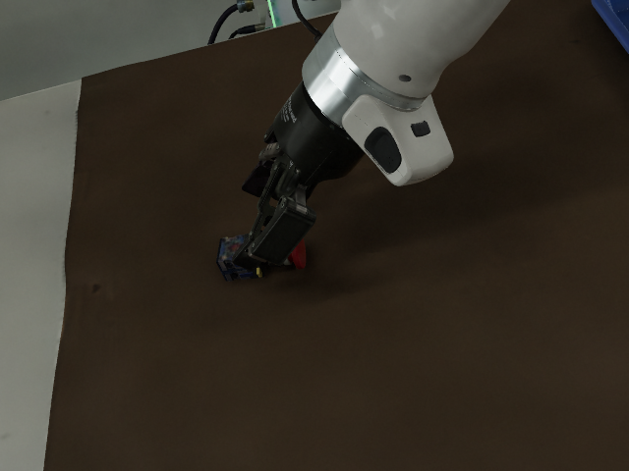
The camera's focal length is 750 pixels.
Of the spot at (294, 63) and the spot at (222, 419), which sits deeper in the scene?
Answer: the spot at (294, 63)
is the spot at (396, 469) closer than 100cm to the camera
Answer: yes
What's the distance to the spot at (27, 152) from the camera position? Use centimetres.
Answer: 93.3cm
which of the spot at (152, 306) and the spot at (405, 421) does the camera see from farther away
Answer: the spot at (152, 306)
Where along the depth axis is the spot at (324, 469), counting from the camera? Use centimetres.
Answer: 56.3cm
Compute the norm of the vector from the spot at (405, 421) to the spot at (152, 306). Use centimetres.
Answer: 26.9cm
